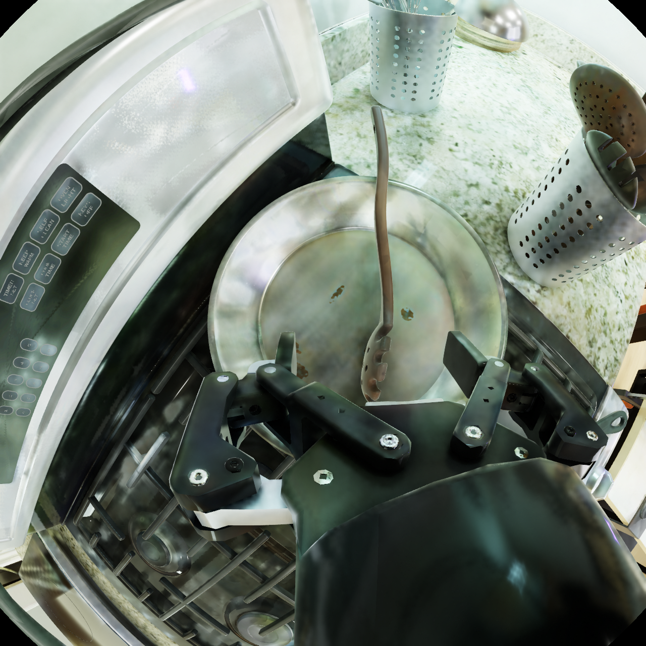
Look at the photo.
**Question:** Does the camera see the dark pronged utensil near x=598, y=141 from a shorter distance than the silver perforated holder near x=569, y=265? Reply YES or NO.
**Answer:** YES.

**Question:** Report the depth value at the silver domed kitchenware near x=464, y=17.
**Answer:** ~162 mm.

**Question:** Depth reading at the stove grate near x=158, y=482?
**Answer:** ~296 mm.

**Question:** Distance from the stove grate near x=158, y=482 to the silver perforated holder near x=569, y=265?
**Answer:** ~539 mm.

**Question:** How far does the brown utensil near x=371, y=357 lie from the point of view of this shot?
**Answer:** ~225 mm.

